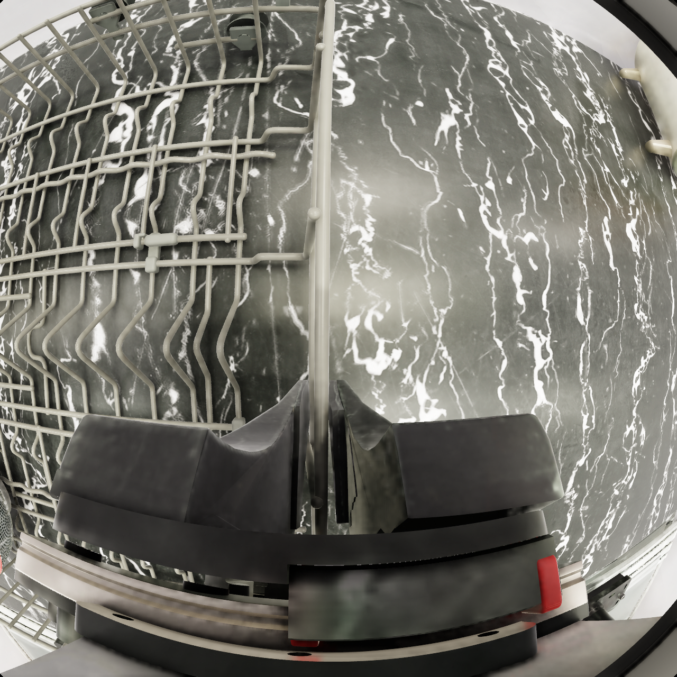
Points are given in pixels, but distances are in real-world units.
[request] How far is pixel x=141, y=88 located from pixel x=308, y=492?
[reply] The distance from pixel x=141, y=88 to pixel x=308, y=492 is 336mm.
[request] What's the depth to pixel x=308, y=492?
[reply] The camera sees pixel x=308, y=492 at a depth of 206mm.
[request] Are the camera and pixel x=439, y=180 more than 100mm apart? True or false?
[reply] True.
